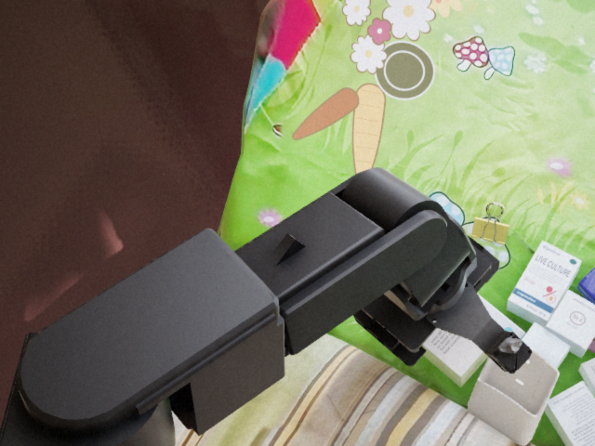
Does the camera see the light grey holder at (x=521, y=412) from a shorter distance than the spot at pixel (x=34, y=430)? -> no
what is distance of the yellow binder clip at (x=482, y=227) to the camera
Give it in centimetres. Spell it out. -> one hundred twelve centimetres
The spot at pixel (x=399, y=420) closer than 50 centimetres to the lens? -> no
